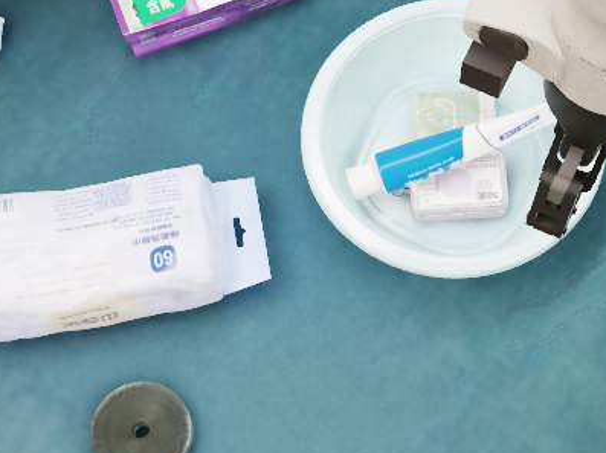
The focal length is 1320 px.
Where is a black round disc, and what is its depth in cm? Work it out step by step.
Pixel: (165, 406)
Endpoints: (91, 431), (192, 431)
Size in pixels = 192 − 91 = 101 px
Real size ≈ 8.8 cm
Distance from the camera = focal length × real size / size in pixels = 1320 × 8.8 / 101 = 115.0 cm
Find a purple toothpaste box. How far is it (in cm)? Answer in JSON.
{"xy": [144, 2], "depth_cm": 123.3}
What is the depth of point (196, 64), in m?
1.26
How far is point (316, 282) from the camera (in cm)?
119.6
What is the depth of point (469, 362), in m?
1.17
